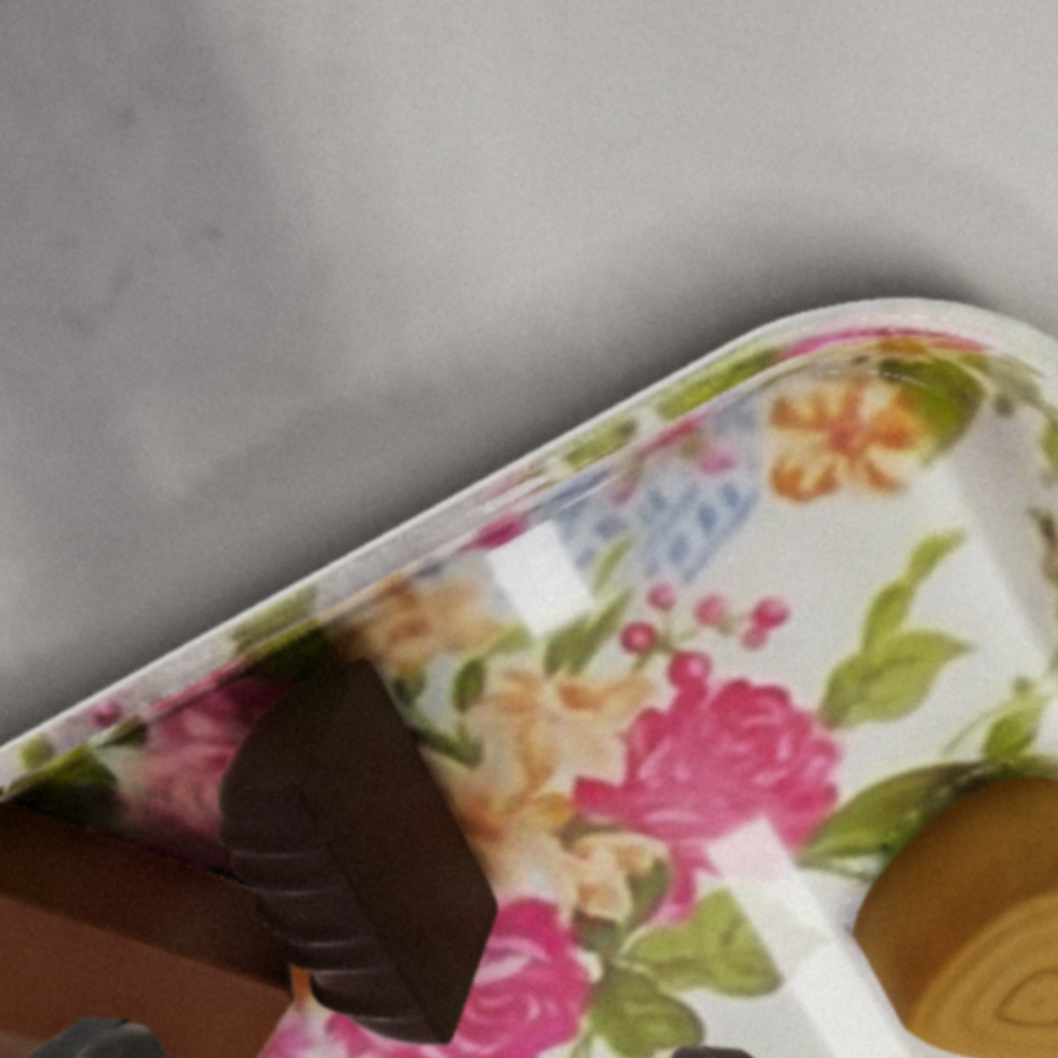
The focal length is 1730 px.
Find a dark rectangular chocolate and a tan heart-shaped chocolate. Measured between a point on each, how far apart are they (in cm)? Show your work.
Dark rectangular chocolate: pixel (358, 790), depth ≈ 16.4 cm
Tan heart-shaped chocolate: pixel (1013, 910), depth ≈ 17.1 cm
Offset across the image ≈ 6.6 cm
Depth offset = 17.1 − 16.4 = 0.7 cm
Distance = √(offset across the image² + depth offset²) = √(6.6² + 0.7²) = 6.6 cm
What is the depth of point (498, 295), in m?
0.163
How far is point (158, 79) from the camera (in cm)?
15.3
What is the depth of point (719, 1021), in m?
0.198
